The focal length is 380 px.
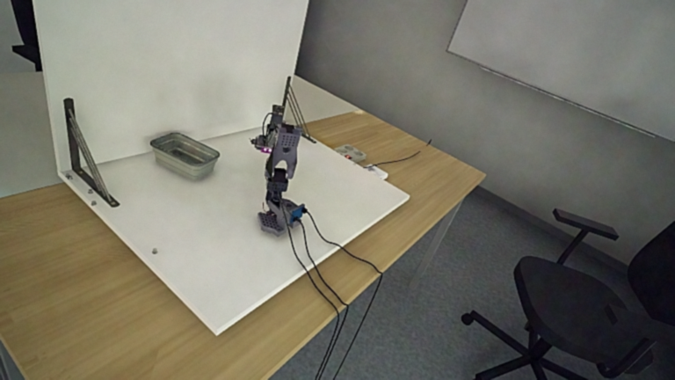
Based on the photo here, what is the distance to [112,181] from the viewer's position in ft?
3.121

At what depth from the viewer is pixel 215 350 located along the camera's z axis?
67.4 cm

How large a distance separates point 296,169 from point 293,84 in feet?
2.977

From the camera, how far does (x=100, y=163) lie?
3.280 ft

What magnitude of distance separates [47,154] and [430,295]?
175.3 cm

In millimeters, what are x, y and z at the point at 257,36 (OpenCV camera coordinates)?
(-255, -487, 1200)

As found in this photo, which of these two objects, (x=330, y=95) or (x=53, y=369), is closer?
(x=53, y=369)

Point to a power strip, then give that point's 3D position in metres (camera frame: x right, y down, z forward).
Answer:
[357,154], at (0.078, -0.140, 1.485)

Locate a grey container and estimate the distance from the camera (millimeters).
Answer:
[199,157], 1108 millimeters

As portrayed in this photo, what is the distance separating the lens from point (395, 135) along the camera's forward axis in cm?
177.9

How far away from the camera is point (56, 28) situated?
30.54 inches

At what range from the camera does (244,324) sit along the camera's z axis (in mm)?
733

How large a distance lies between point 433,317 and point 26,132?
1781mm

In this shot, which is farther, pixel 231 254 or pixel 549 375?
pixel 549 375

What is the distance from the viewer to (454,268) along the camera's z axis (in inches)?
89.42

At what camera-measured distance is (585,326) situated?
4.581 ft

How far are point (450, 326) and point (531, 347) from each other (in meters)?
0.360

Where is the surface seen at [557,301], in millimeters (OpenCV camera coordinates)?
(862, 435, 1479)

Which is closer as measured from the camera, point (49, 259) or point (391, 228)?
point (49, 259)
